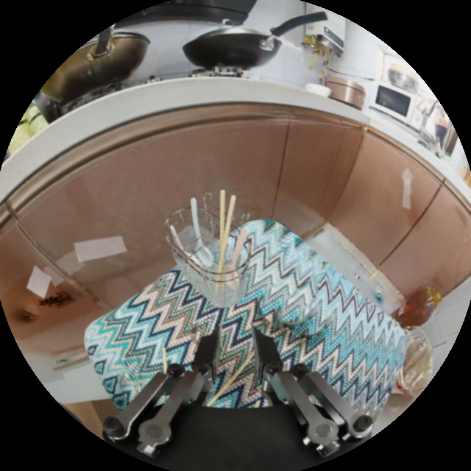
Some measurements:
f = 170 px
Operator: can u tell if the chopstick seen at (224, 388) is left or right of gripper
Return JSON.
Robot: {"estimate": "left"}
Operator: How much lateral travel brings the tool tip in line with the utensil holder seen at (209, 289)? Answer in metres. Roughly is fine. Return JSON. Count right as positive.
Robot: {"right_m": -0.04}
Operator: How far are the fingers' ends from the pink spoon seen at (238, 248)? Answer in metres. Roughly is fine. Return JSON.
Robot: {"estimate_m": 0.12}
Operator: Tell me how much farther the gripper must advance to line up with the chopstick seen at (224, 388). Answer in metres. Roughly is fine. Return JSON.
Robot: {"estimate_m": 0.07}
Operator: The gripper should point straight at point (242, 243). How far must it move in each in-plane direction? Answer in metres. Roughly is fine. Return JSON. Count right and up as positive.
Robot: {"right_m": 0.01, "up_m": 0.07}
